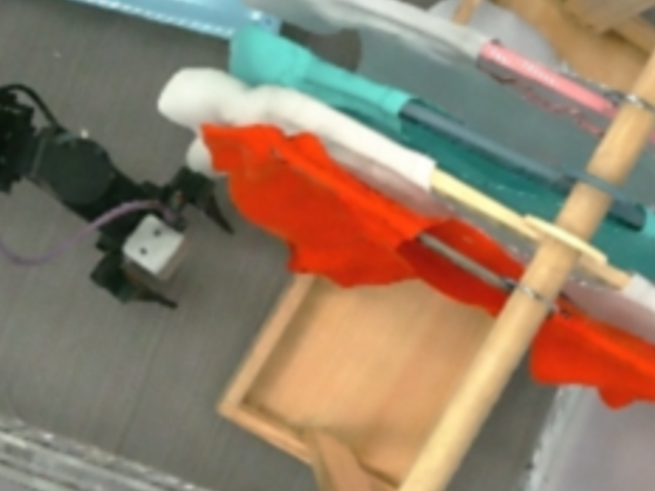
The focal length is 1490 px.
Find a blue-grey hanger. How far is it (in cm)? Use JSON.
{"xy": [563, 182], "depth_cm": 107.7}
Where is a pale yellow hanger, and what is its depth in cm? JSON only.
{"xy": [532, 232], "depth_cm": 108.9}
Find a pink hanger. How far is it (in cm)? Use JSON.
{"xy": [551, 80], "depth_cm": 107.5}
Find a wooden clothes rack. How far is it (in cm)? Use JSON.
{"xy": [334, 368], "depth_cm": 155.3}
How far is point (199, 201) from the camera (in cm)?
135.9
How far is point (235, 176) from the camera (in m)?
1.30
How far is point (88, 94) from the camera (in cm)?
147.7
